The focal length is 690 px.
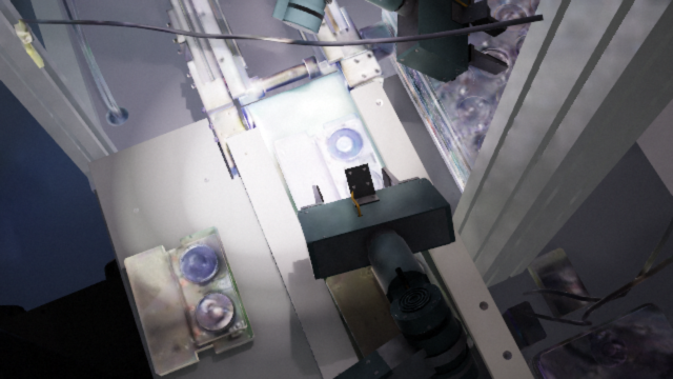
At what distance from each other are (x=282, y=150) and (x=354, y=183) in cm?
19.4

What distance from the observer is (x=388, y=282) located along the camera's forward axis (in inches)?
23.96

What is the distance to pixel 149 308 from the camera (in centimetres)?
84.9

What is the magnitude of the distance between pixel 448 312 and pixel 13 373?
574mm

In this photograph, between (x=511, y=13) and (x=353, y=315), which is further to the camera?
(x=511, y=13)

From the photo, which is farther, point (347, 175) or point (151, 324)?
point (151, 324)

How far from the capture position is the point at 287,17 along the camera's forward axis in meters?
0.80

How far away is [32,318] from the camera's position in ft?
4.62

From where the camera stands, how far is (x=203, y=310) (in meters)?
0.83

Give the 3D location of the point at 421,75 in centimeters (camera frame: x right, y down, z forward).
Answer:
(12.1, -16.3, 99.2)

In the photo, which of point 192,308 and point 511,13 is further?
point 511,13

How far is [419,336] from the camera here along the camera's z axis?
57.8cm

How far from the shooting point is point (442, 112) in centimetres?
96.8

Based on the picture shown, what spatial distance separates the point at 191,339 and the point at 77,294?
69.4 centimetres

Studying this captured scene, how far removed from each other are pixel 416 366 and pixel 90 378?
75.7 centimetres

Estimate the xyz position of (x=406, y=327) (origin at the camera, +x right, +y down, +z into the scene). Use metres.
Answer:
(0.058, 0.114, 0.570)

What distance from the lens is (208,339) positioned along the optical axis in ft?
2.70
